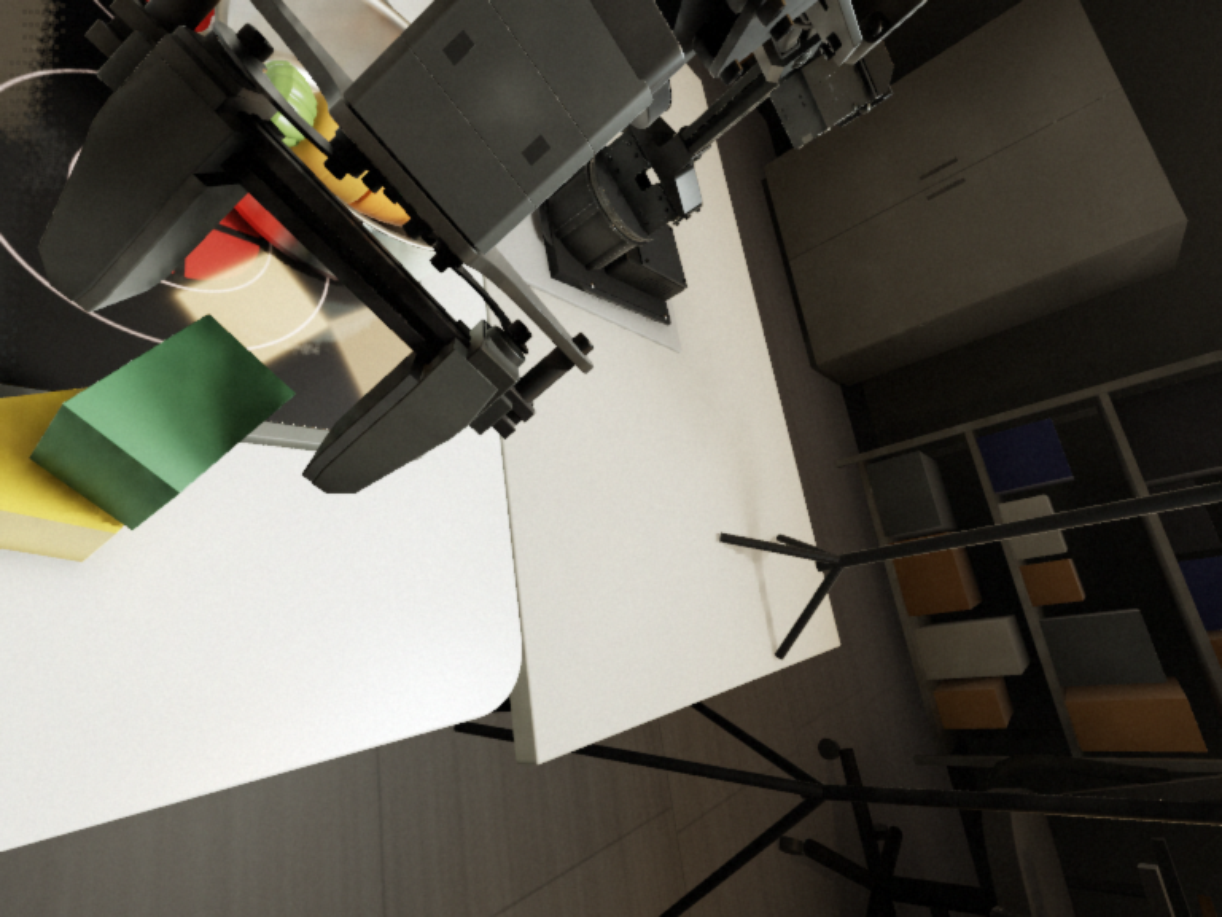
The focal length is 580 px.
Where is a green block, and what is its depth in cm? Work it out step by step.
Pixel: (186, 382)
Opposite edges: (73, 489), (243, 344)
Size in pixels = √((243 - 73)² + (489 - 344)²) = 223 px
Physical size ≈ 5.1 cm
Distance from the camera = focal length × physical size / size in pixels = 580 × 5.1 / 223 = 13.3 cm
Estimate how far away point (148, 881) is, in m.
0.556
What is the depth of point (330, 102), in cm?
8.5
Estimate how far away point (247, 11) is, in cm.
22.4
